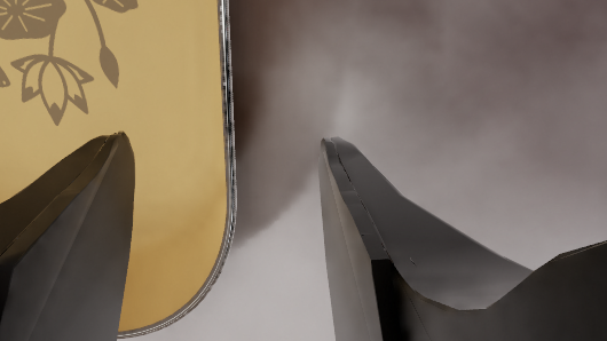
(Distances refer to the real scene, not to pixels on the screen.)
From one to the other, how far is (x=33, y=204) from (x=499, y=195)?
4.36 inches

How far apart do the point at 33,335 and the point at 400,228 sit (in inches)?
1.80

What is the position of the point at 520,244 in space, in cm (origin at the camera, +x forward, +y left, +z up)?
(18.0, -5.1, -1.7)

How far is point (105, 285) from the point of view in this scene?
12.2cm

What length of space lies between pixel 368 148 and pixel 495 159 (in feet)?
0.099

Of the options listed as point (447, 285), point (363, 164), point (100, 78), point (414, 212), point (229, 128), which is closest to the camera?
point (447, 285)

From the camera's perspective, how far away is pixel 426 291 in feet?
0.237

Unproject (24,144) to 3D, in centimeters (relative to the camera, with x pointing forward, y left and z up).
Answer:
(22.1, 8.1, 0.7)

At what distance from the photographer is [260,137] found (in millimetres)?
194

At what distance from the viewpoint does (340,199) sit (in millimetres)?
108

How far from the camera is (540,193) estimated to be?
17.3 cm

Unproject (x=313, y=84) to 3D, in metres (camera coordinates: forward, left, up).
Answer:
(0.182, -0.002, 0.021)

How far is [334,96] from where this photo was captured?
0.596ft

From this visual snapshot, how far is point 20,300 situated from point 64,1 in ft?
0.425

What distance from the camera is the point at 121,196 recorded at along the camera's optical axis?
0.135 m

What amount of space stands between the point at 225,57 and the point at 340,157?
0.116 feet

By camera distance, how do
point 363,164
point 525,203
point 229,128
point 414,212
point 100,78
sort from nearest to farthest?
1. point 414,212
2. point 363,164
3. point 229,128
4. point 525,203
5. point 100,78

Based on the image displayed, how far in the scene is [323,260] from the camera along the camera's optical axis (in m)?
0.202

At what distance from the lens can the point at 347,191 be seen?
109mm

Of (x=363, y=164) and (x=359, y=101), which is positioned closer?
(x=363, y=164)

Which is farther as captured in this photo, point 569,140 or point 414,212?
point 569,140

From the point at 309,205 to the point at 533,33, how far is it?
0.071 metres
